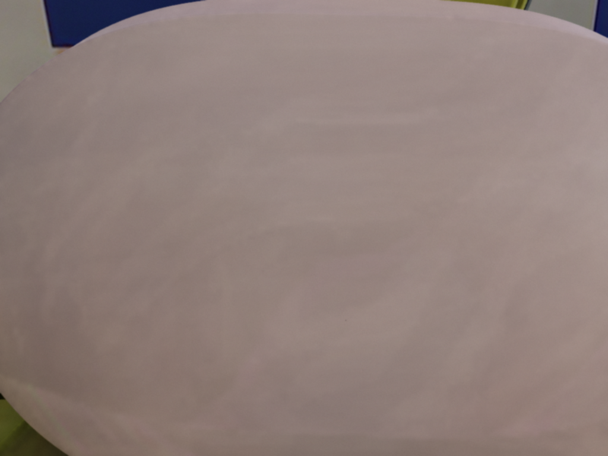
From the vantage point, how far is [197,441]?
0.055m

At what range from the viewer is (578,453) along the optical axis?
0.180 feet

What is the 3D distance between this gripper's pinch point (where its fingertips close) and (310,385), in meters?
0.048

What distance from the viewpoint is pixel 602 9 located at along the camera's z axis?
0.677m

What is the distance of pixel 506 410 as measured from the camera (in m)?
0.053

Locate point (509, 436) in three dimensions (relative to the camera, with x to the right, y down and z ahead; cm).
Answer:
(1.5, 1.5, 5.4)

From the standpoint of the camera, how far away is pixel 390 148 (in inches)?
1.83

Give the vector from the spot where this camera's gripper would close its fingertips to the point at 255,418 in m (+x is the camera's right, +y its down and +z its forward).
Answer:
(-0.008, -0.008, -0.045)

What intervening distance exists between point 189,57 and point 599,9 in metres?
0.717

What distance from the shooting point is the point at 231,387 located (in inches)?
2.08

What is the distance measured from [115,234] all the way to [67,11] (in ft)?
2.509

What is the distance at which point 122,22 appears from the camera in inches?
2.08

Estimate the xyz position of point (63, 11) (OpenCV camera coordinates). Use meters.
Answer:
(-0.246, -0.221, 0.745)

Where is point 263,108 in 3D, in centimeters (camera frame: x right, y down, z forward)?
(-0.3, -0.8, 4.7)

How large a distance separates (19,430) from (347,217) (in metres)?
0.046

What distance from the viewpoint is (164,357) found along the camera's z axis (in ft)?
0.172

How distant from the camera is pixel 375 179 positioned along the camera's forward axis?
0.154ft

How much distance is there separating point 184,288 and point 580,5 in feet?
2.340

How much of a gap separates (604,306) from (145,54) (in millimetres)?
35
